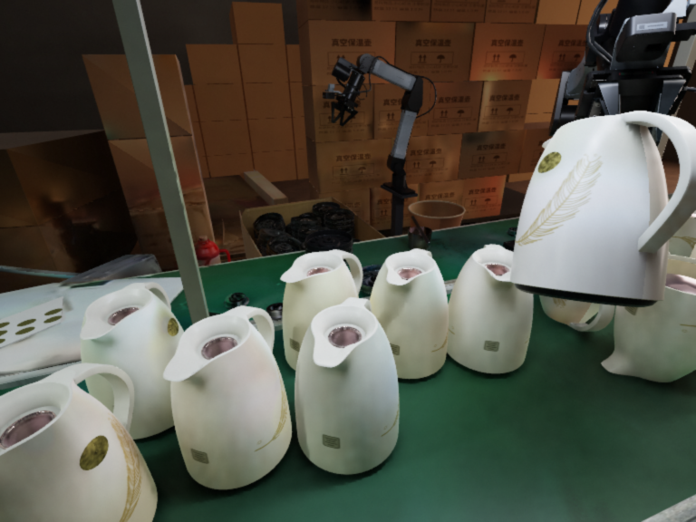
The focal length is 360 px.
Q1. At what distance from the camera does the grey metal post located at x=172, y=192 appear in mm? Number only.
A1. 620

Q2. Could you figure out which of the point at x=356, y=395 and the white kettle located at x=603, y=211 is farther away?
A2. point at x=356, y=395

Q3. Not the pixel distance, the real one: how far is the white kettle located at x=603, y=211 from the grey metal post located at x=172, y=192 in mm? Number only.
A3. 617

